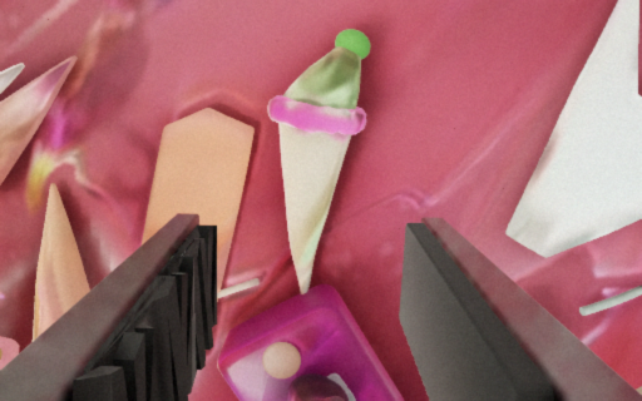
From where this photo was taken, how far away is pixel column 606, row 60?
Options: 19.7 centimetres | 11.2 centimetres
19.7 centimetres
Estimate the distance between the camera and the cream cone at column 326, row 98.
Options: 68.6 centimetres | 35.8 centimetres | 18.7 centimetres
18.7 centimetres
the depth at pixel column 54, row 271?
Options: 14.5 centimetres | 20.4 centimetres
20.4 centimetres
